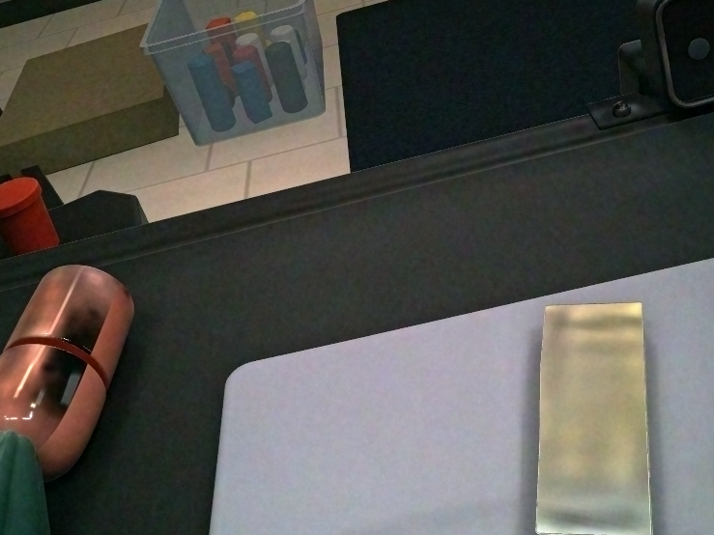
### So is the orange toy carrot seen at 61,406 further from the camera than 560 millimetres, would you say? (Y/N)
N.

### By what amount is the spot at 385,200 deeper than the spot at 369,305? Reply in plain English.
Close to 54 millimetres.

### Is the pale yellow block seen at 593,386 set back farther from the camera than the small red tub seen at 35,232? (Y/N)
N.

